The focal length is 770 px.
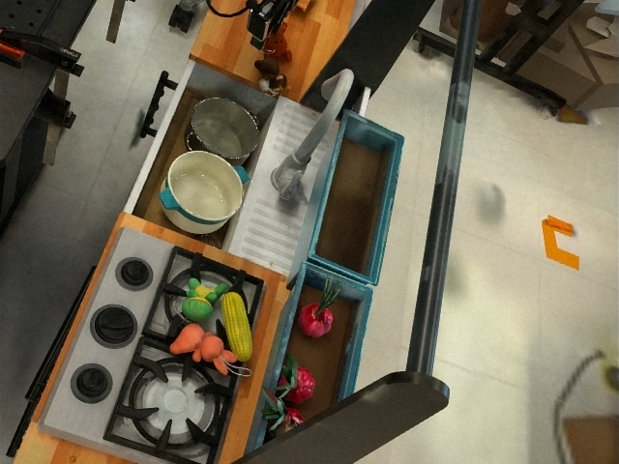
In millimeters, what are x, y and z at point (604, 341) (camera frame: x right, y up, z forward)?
(812, -303, 2120)

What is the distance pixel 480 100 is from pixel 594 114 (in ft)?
1.528

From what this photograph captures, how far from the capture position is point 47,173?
1708 mm

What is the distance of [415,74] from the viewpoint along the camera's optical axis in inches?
91.54

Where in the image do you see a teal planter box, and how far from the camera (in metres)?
(350, 211), 1.084 metres

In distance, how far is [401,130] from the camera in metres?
2.194

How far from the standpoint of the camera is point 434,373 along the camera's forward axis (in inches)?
73.17

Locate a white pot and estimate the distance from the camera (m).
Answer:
(207,188), 1.270 m

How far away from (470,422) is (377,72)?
97.9 centimetres

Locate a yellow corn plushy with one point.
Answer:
(244, 352)

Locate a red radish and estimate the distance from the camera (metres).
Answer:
(299,382), 0.882 metres

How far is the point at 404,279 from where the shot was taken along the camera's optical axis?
6.410 feet

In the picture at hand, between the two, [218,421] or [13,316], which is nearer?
[218,421]

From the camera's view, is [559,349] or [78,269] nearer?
[78,269]

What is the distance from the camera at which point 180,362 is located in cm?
99.3

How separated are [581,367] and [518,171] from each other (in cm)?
60.9

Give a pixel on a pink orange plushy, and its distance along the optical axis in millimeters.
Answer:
(189, 337), 981 millimeters

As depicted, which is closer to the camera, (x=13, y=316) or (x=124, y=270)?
(x=124, y=270)

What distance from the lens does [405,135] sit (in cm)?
219.1

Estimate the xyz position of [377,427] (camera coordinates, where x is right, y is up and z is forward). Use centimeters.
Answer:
(5.5, -15.7, 61.5)

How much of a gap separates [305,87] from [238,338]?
1.693 ft

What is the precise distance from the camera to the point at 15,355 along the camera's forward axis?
4.933ft

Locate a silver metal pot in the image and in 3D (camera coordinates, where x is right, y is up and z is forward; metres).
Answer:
[230, 120], at (-0.138, 0.195, 1.346)
